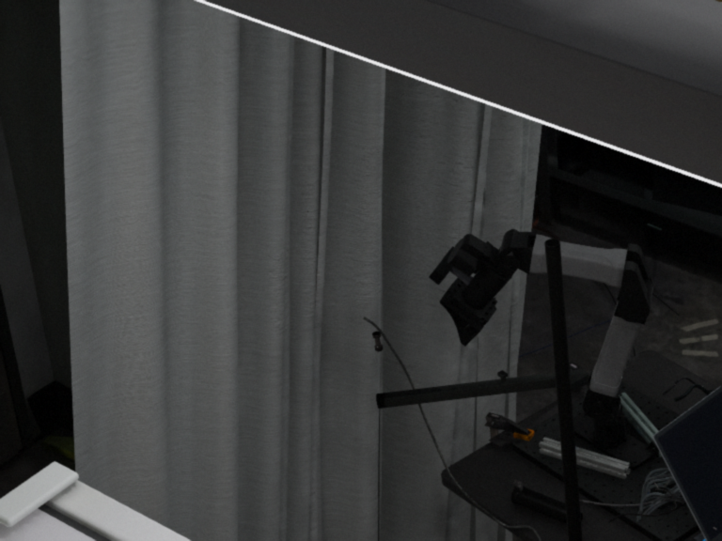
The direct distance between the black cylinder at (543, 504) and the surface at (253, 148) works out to 3 feet.
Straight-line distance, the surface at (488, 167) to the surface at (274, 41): 3 feet.
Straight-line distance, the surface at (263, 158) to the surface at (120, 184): 1 foot.
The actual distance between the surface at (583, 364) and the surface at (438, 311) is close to 6 feet.
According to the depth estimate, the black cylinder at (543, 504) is 14 feet from the camera.
